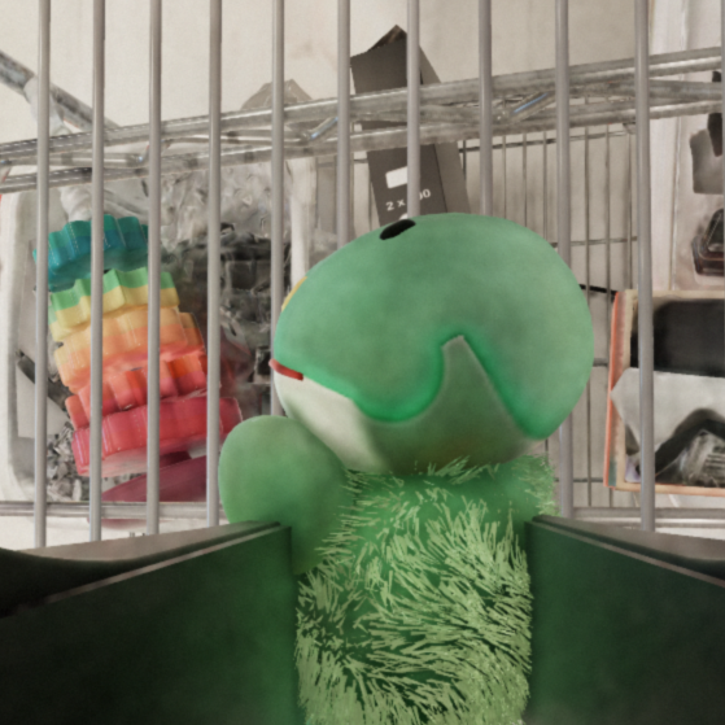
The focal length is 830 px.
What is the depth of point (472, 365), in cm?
7.6
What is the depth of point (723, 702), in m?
0.038
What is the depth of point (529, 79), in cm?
21.6
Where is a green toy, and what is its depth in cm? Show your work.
Position in the image: (397, 462)
Edges: (217, 484), (525, 542)
Size in pixels = sqrt((525 - 217)^2 + (542 - 484)^2) = 313 px
Real size: about 3.2 cm
Distance from the camera = focal length * real size / size in pixels = 830 * 3.2 / 313 = 8.5 cm
